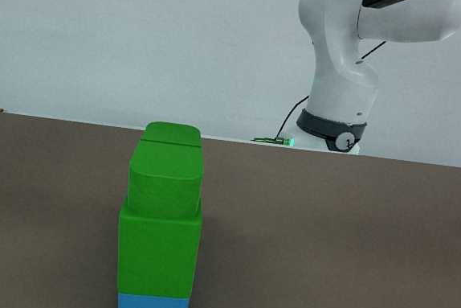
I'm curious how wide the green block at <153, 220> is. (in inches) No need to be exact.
About 1 inch

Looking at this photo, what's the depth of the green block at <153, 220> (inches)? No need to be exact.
About 4 inches

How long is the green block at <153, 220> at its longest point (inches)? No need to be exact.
About 3 inches

